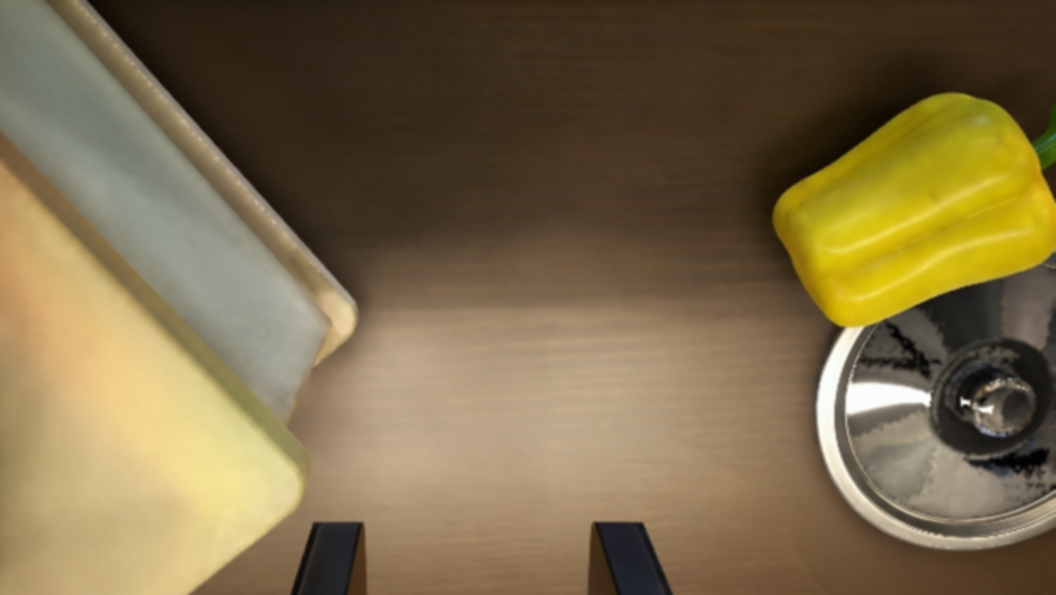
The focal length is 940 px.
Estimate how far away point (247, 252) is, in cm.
23.7
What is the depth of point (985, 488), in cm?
28.2
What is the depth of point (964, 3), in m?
0.245
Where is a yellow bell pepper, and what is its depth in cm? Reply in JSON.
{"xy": [961, 194], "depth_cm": 21.6}
